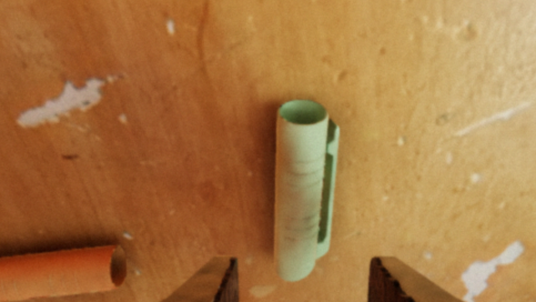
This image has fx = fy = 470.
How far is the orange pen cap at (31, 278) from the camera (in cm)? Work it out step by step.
Physical size ≈ 1.4 cm
Opposite edges: (29, 253), (34, 298)
Size in pixels = √((34 − 29)² + (298 − 253)²) = 45 px
Distance = focal length × physical size / size in pixels = 470 × 1.4 / 45 = 14.6 cm
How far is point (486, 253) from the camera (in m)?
0.154
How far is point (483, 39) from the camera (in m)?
0.117
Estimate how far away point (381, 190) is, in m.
0.141
